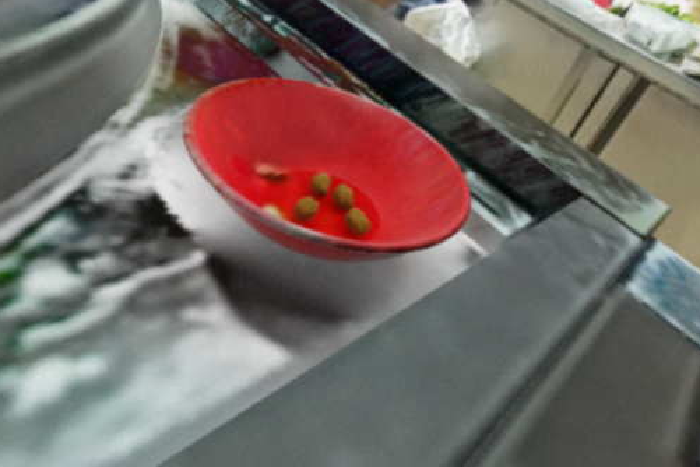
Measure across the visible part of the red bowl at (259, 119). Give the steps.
Actual size ≈ 13.6 cm
Edges: (183, 120), (463, 225)
Size in the image = √((463 - 183)² + (225 - 120)²) = 299 px
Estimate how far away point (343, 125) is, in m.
0.292
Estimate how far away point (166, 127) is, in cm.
26.2
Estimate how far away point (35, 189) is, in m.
0.196
